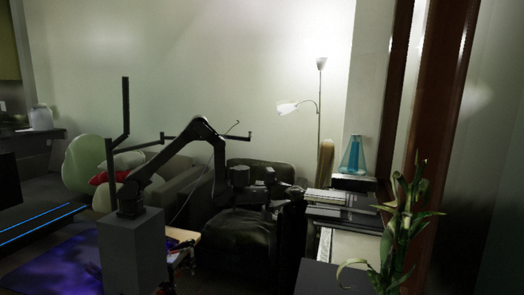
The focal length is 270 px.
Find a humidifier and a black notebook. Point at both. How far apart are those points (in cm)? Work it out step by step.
Humidifier: at (349, 165), depth: about 112.9 cm
Black notebook: at (334, 214), depth: about 82.5 cm
Offset across the image: about 19.3 cm
Depth offset = 112.9 - 82.5 = 30.4 cm
Distance = sqrt(offset across the image^2 + depth offset^2) = sqrt(19.3^2 + 30.4^2) = 36.0 cm
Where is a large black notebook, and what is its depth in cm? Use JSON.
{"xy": [351, 225], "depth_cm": 80.1}
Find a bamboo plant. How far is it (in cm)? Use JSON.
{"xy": [416, 190], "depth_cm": 38.1}
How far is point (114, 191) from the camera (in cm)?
130.3
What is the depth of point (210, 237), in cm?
198.2
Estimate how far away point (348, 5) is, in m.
2.077
